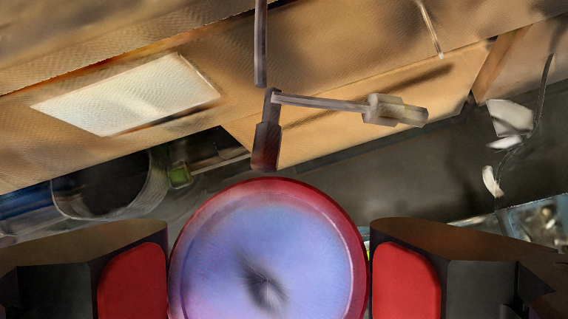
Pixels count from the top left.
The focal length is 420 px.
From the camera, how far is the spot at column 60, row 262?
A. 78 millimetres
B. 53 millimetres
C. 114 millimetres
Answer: C. 114 millimetres
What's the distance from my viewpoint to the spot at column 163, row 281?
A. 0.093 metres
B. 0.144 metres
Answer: B. 0.144 metres
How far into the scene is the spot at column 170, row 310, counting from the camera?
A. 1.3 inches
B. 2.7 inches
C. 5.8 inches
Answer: C. 5.8 inches
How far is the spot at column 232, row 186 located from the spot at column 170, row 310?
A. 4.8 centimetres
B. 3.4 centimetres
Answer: A. 4.8 centimetres
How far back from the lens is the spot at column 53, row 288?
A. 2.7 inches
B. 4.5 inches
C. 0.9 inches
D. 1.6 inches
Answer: B. 4.5 inches
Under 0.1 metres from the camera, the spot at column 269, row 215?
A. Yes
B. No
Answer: B. No
